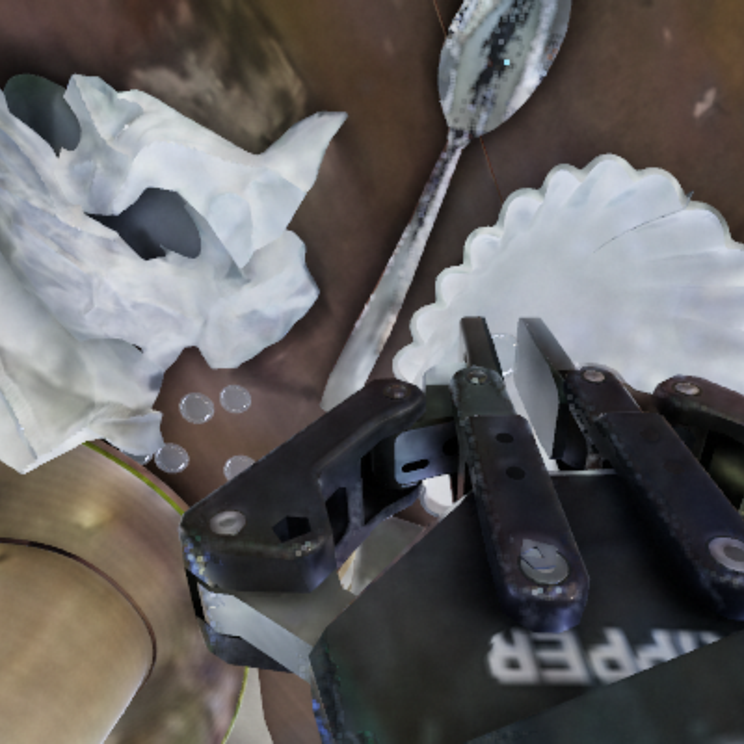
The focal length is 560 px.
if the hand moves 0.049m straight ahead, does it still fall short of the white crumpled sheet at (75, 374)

Yes

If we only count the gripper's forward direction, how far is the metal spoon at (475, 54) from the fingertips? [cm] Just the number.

9.3

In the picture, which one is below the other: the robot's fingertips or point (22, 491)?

Point (22, 491)

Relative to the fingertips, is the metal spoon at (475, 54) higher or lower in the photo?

Higher

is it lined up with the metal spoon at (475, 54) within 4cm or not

No

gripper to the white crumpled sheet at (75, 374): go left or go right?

left

